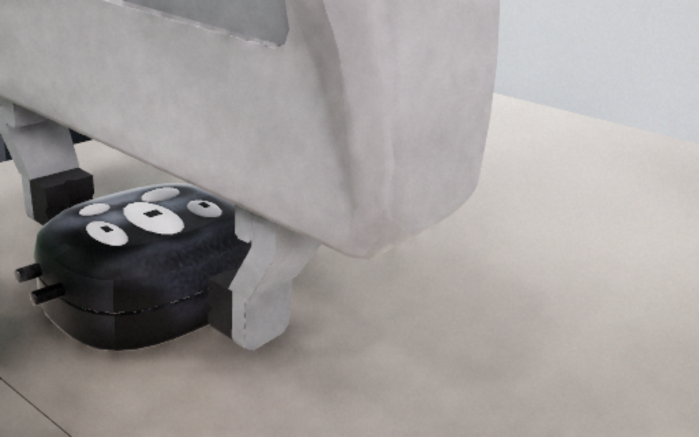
Operator: how far between the spot at pixel (671, 425) and the spot at pixel (632, 171)
(Unit: cm) Leave out the unit.
Robot: 20.6
Operator: Which sits in front relative to the camera, the spot at pixel (639, 294) or the spot at pixel (373, 119)?
Robot: spot at pixel (373, 119)
Operator: Ranking the spot at pixel (632, 171) and the spot at pixel (0, 422) by distance from the camera, which comes out farther?
Robot: spot at pixel (632, 171)
